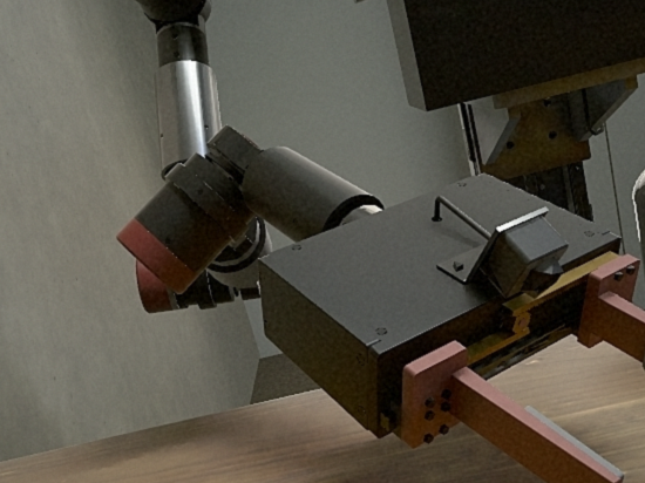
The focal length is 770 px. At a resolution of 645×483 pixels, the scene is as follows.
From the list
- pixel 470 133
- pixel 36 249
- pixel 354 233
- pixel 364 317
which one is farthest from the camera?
pixel 36 249

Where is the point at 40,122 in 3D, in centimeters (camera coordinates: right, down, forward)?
(-54.2, -22.8, 148.1)

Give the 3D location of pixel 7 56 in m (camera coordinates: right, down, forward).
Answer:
(-0.574, -0.336, 1.410)

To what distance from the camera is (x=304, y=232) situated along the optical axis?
0.401 m

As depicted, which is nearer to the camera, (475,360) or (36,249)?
(475,360)

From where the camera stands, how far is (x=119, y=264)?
67.45 inches

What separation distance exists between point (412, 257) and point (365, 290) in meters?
0.033

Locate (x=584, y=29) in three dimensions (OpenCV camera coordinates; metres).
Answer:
(0.249, -0.201, 0.745)

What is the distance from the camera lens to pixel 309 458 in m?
0.414

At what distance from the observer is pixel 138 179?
2.070m

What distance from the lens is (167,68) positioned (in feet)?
2.612

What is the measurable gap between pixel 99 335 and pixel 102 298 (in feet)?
0.334

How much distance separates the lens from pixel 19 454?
1.058 metres

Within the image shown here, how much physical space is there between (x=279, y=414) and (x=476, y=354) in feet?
0.675

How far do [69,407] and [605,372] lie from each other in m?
1.033

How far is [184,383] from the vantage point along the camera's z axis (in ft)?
6.476

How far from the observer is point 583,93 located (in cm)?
86.9

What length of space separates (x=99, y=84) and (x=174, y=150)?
1284mm

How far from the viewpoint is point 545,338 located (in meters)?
0.336

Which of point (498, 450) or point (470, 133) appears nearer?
point (498, 450)

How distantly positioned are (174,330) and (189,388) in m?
0.160

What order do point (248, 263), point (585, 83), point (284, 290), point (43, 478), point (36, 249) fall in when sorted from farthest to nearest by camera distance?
point (36, 249), point (585, 83), point (248, 263), point (43, 478), point (284, 290)

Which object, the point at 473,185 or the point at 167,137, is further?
the point at 167,137
